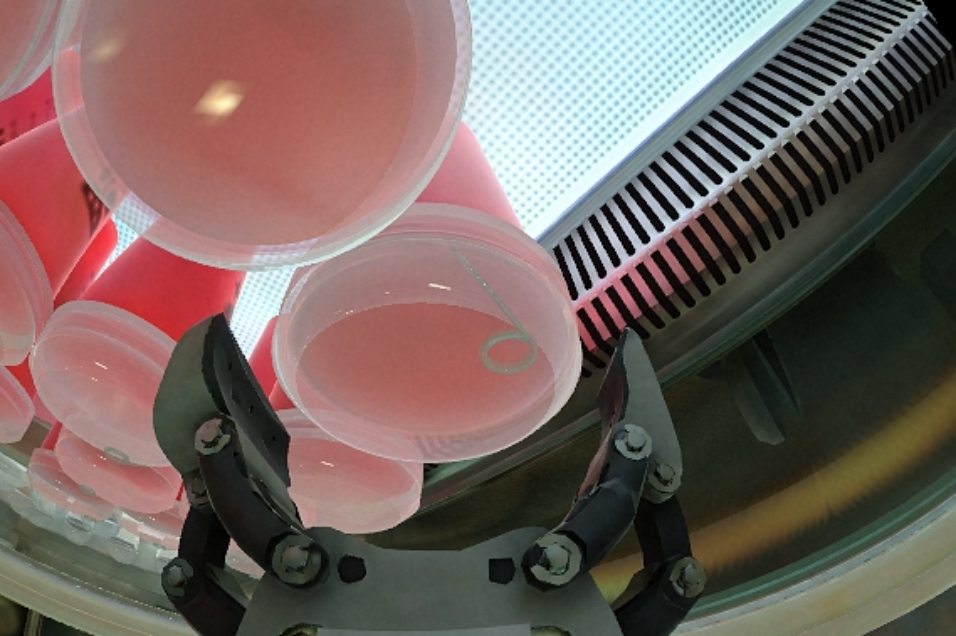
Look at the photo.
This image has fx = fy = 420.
[request] Robot self-check: advance 14 centimetres in gripper direction; still short of the spot at (73, 281)?
[reply] No.
[request] Robot self-check: advance 7.8 centimetres in gripper direction; still short of the spot at (674, 187)?
[reply] Yes.
[request] Robot self-check: advance 3 centimetres in gripper direction; still short of the spot at (105, 286)?
[reply] No.
[request] In the left-right direction, how far is the spot at (105, 286) from the fingers? Use centimetres. Digits only. Positive means right.
[reply] -13.5
[request] What's the left-right separation from the fingertips to the spot at (674, 187)? Use centimetres. Digits only. Count right as positive.
[reply] 15.0
